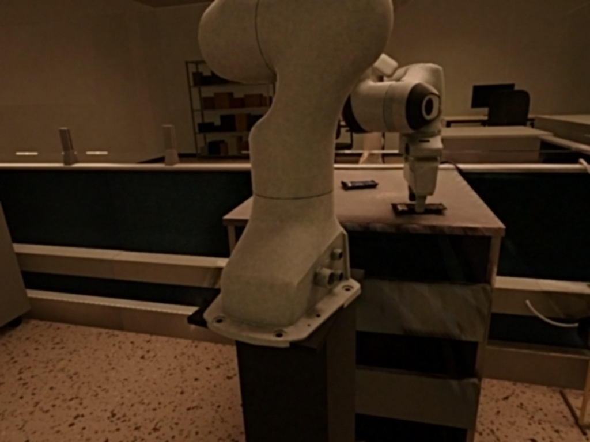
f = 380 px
<question>Which is the more faraway one, the black wrapped bar @ (433, 207) or the spot at pixel (365, 354)? Answer in JSON.</question>
<answer>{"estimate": "spot at pixel (365, 354)"}</answer>
<question>Which is the more faraway one, the spot at pixel (235, 272) or the spot at pixel (105, 289)? Answer in JSON.</question>
<answer>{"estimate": "spot at pixel (105, 289)"}</answer>
<question>Which is the more faraway one, the spot at pixel (194, 415) or the spot at pixel (96, 167)? Answer in JSON.</question>
<answer>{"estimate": "spot at pixel (96, 167)"}</answer>
<question>Which is the more faraway one, the spot at pixel (227, 13) or the spot at pixel (582, 285)? Answer in JSON.</question>
<answer>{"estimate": "spot at pixel (582, 285)"}</answer>
